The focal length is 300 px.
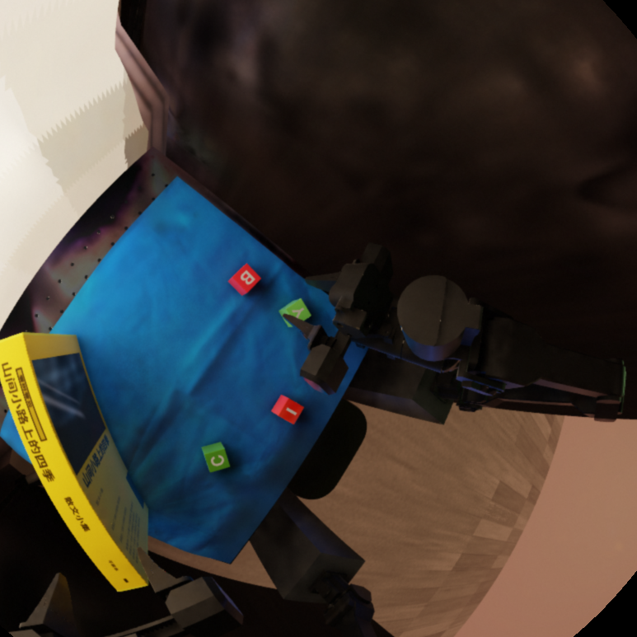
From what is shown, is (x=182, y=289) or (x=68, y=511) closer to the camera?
(x=68, y=511)

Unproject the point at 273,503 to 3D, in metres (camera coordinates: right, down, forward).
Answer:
(-0.068, 0.302, 0.421)

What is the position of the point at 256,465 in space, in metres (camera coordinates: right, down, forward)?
(-0.090, 0.226, 0.414)

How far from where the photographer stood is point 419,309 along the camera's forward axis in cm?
22.1

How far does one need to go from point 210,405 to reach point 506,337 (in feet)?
1.23

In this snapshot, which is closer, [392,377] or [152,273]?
[152,273]

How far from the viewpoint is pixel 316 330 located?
321 millimetres

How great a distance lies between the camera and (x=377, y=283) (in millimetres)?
287

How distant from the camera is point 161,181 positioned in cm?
37.2

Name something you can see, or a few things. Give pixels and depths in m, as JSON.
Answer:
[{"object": "yellow box", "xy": [100, 508], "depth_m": 0.186}]

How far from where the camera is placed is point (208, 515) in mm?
370

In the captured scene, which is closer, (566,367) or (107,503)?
(107,503)

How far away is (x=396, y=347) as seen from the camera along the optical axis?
0.30m

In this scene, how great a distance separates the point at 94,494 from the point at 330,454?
3.225 ft

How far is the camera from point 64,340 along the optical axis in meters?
0.26

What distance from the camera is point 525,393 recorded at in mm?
408

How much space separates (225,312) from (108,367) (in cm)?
18.4

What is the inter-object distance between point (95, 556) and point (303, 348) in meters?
0.40
